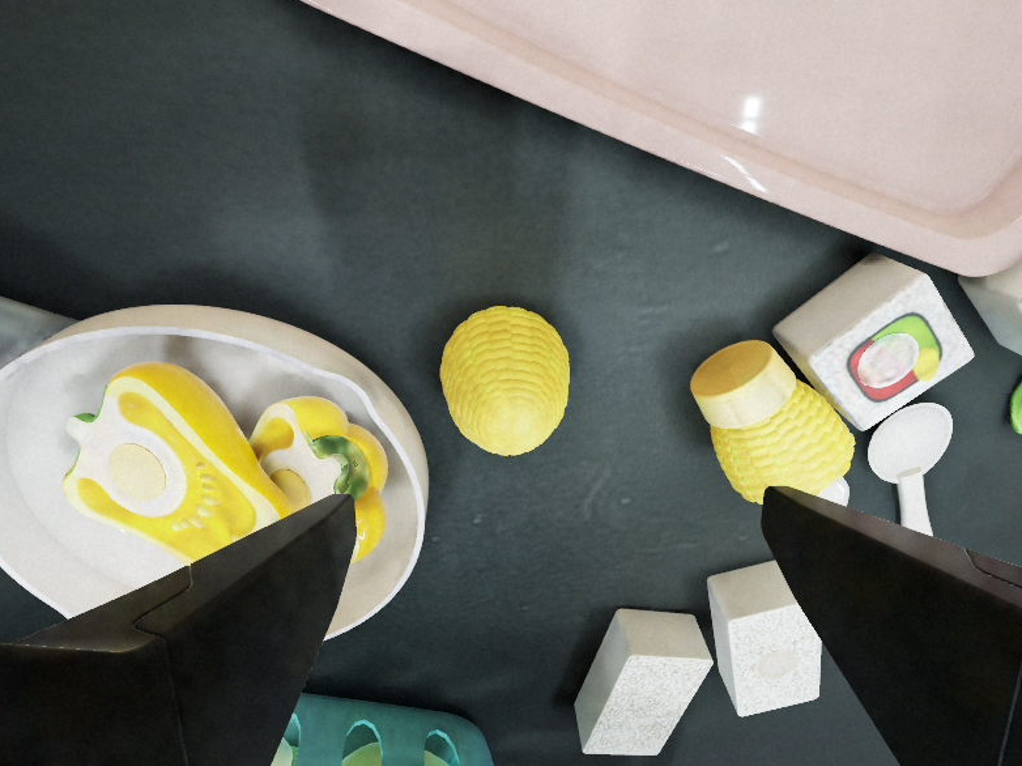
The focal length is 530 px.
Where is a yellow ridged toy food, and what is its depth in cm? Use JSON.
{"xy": [511, 349], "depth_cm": 13.7}
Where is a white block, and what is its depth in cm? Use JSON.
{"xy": [855, 333], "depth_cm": 14.6}
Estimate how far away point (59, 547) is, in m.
0.16
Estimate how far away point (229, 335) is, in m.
0.12
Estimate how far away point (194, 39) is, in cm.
12.0
